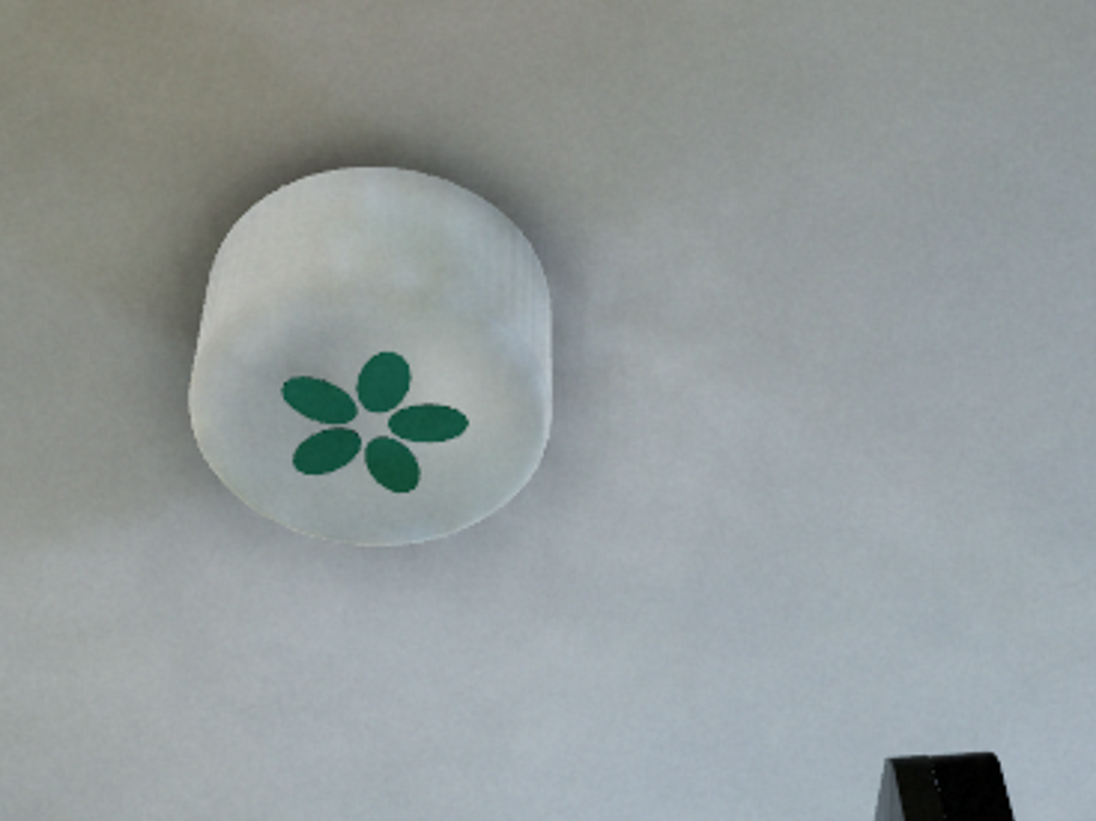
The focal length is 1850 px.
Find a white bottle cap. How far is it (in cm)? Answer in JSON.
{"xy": [395, 371], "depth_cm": 14.6}
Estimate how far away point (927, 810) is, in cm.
11.3
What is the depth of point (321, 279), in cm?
14.1
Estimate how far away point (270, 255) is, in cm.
14.6
